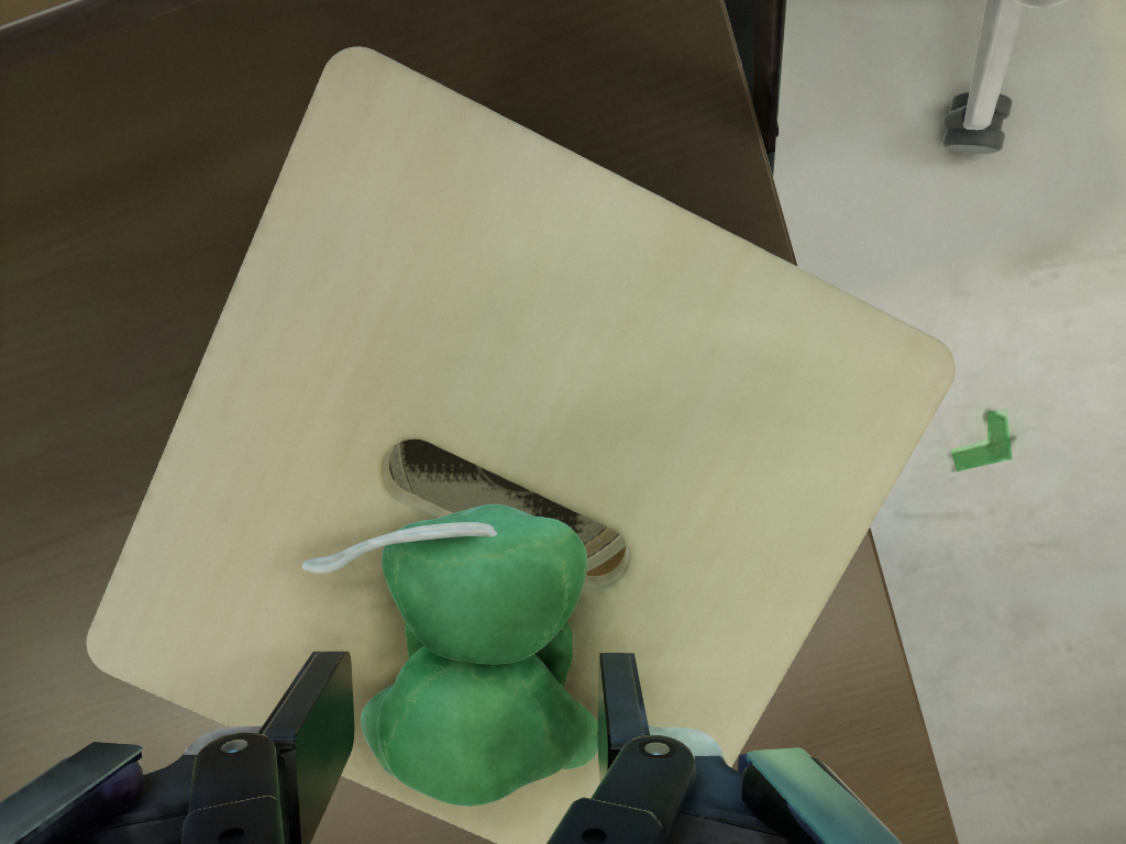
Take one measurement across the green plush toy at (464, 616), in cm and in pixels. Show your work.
Actual span ~ 5.7 cm
Endpoints: (430, 519), (524, 785)
Span in pixels = sqrt((524 - 430)**2 + (785 - 519)**2) = 282 px
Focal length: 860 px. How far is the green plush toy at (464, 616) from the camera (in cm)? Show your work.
Depth = focal length * actual span / span in pixels = 860 * 5.7 / 282 = 17.4 cm
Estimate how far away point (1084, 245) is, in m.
0.984
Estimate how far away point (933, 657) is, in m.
1.075
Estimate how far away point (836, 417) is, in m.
0.188
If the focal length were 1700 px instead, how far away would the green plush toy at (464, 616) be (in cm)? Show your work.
Depth = focal length * actual span / span in pixels = 1700 * 5.7 / 282 = 34.4 cm
